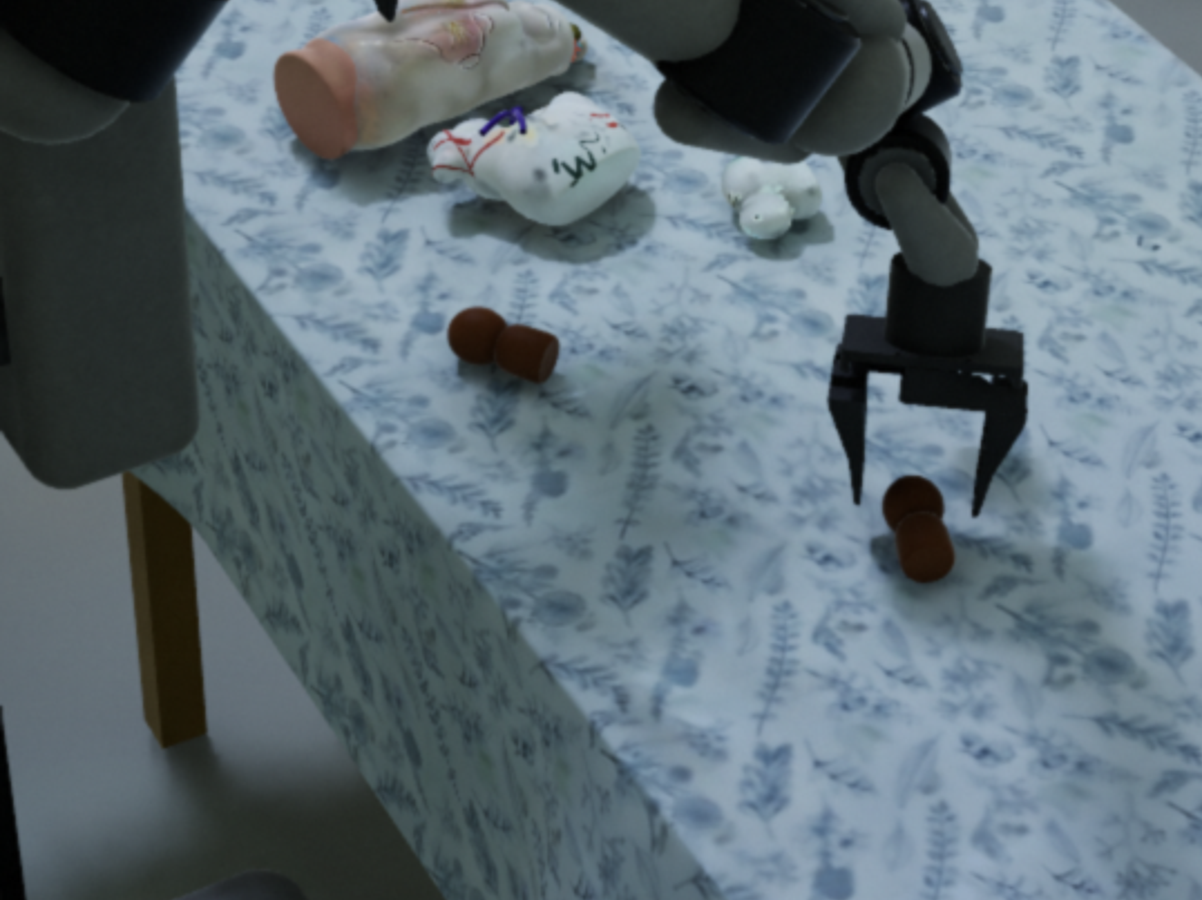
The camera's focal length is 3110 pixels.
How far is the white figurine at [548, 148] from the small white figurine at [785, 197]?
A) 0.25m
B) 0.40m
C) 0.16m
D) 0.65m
C

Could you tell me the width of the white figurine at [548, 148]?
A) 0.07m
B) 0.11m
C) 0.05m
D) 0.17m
B

